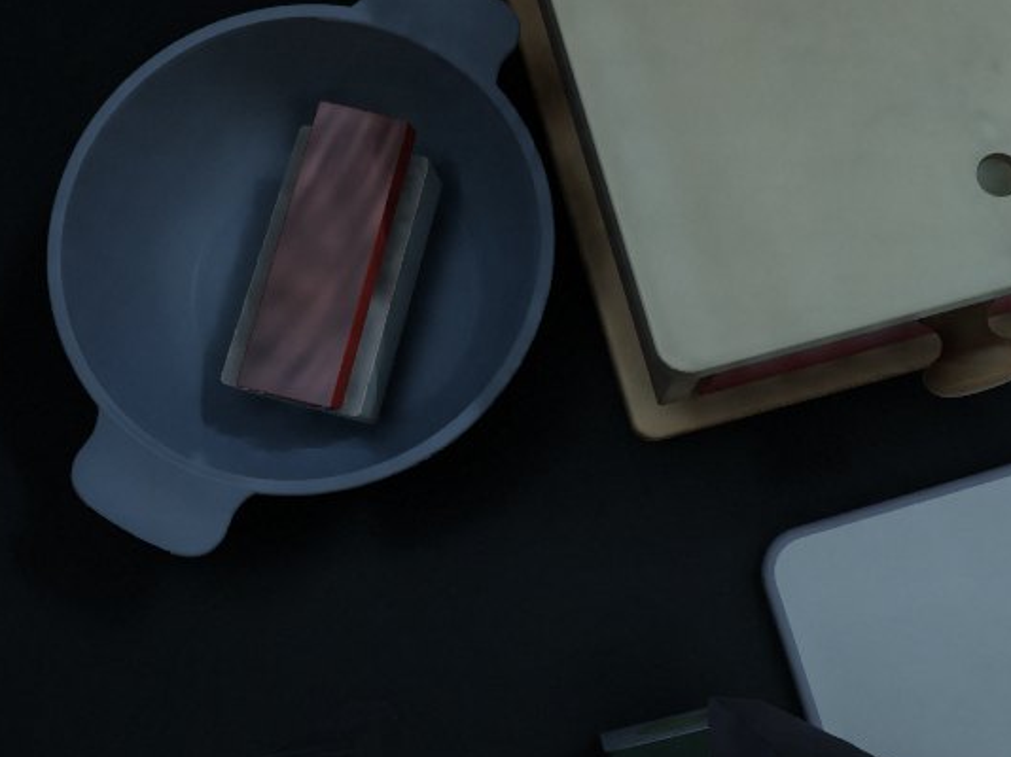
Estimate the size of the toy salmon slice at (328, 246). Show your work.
Physical size ≈ 7.5 cm
Edges: (287, 399), (366, 111)
Size in pixels = √((366 − 287)² + (399 − 111)²) = 299 px
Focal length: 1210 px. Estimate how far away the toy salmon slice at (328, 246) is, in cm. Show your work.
Distance from the camera = focal length × physical size ÷ size in pixels = 1210 × 7.5 ÷ 299 = 30.4 cm
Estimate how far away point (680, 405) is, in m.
0.32
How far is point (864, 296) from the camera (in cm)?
22.9
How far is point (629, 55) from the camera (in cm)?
23.8
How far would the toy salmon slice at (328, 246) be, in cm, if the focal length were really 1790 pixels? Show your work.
Distance from the camera = focal length × physical size ÷ size in pixels = 1790 × 7.5 ÷ 299 = 44.9 cm
